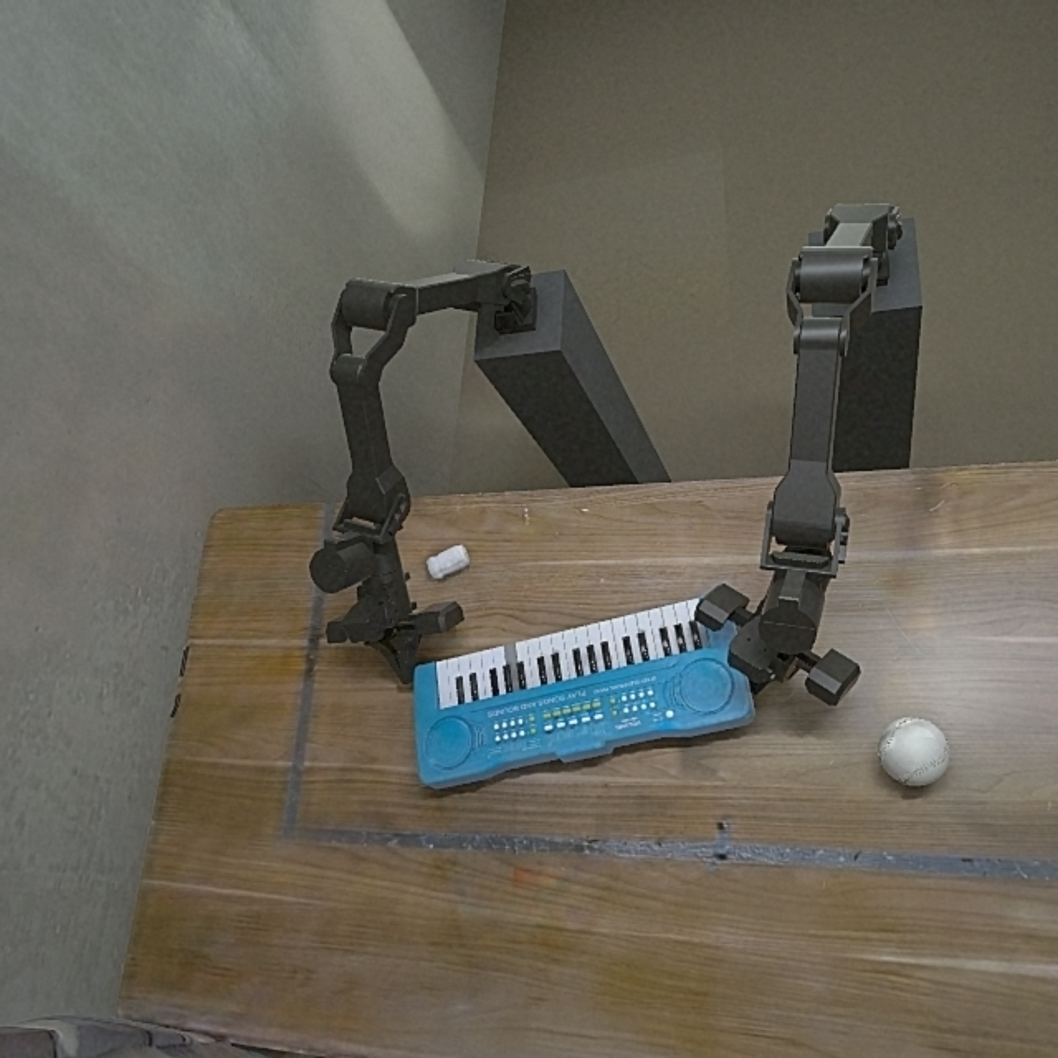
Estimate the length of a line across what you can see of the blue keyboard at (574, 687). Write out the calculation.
True size ≈ 16.3 cm
Edge pixels: (563, 631), (589, 756)
Size in pixels = √((589 − 563)² + (756 − 631)²) = 128 px
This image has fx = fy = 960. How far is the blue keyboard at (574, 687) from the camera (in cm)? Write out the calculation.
Distance from the camera = focal length × true size / size in pixels = 960 × 16.3 / 128 = 122.2 cm
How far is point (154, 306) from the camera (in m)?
1.429
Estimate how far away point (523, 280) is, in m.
1.362
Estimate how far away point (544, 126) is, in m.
2.729
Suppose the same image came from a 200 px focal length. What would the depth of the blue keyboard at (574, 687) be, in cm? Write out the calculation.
Distance from the camera = focal length × true size / size in pixels = 200 × 16.3 / 128 = 25.5 cm
